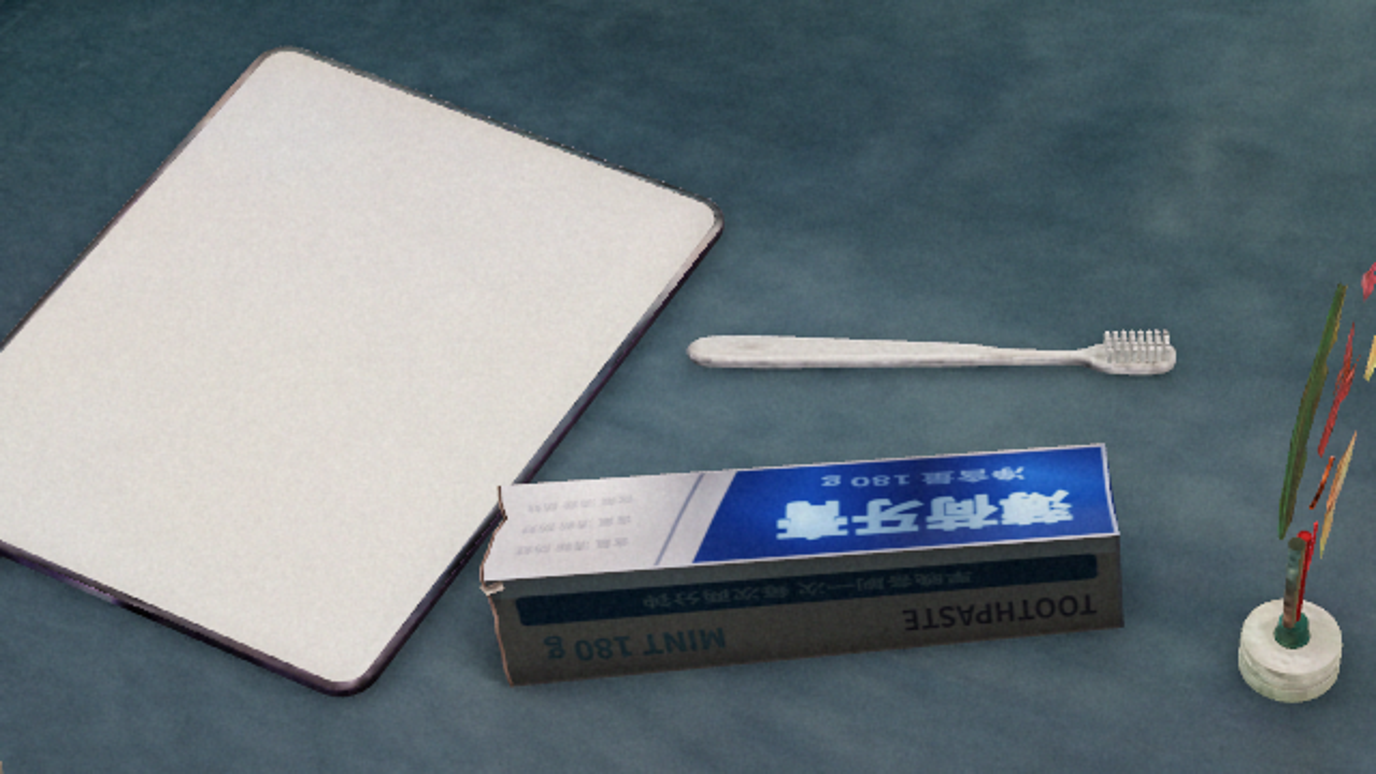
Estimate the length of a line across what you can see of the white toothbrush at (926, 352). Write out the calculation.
Physical size ≈ 19.5 cm
Edges: (686, 352), (1176, 352)
Apparent size = 1176 - 686 = 490 px
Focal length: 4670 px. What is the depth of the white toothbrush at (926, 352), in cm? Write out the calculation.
Depth = focal length · physical size / apparent size = 4670 · 19.5 / 490 = 185.8 cm
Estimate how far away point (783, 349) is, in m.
1.860
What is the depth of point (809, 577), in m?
1.739
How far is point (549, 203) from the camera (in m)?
1.920
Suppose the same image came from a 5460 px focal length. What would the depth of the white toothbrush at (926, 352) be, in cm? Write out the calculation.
Depth = focal length · physical size / apparent size = 5460 · 19.5 / 490 = 217.3 cm
